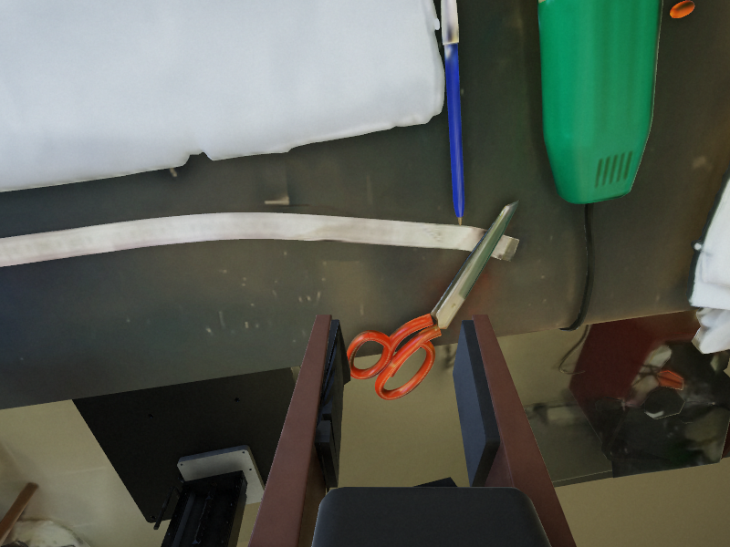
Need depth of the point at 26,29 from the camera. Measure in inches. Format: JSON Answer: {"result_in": 8.5}
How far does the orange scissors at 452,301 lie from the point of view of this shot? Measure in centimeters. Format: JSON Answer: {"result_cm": 30.8}
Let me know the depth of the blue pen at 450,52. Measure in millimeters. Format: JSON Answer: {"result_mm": 238}
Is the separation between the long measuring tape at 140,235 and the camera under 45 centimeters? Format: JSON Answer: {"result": true}
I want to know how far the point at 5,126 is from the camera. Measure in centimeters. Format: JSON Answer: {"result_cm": 23.3}
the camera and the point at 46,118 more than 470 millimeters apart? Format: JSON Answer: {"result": false}
